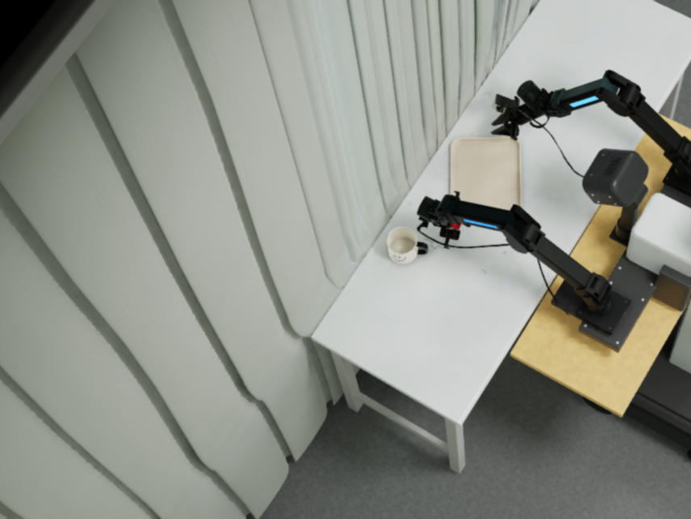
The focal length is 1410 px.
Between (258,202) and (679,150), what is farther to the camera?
(679,150)

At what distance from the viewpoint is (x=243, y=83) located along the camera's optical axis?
2965 millimetres

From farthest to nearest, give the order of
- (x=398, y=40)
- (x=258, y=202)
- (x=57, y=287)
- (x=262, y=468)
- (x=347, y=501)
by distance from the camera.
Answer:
(x=347, y=501) > (x=262, y=468) > (x=398, y=40) > (x=258, y=202) > (x=57, y=287)

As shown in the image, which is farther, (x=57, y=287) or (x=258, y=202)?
(x=258, y=202)

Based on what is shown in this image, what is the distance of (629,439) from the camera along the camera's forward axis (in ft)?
15.810

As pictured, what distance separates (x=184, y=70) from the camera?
2736 mm

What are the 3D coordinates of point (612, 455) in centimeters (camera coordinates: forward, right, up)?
(480.3, 91.5, -66.9)

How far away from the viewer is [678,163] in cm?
412.5

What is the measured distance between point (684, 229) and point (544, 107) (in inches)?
22.69

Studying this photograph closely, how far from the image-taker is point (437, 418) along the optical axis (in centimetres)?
491.4

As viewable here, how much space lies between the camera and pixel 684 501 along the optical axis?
185.76 inches

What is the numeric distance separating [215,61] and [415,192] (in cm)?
169.5

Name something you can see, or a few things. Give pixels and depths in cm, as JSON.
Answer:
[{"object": "cream mug", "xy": [398, 248], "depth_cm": 434.6}]

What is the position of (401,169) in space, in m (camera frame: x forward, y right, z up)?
(4.241, 0.169, 0.272)

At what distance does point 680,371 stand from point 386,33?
1.737 meters

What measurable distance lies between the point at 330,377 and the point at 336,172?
1.140 m

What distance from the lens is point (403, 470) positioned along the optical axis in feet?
15.920

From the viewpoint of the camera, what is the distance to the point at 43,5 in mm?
2962
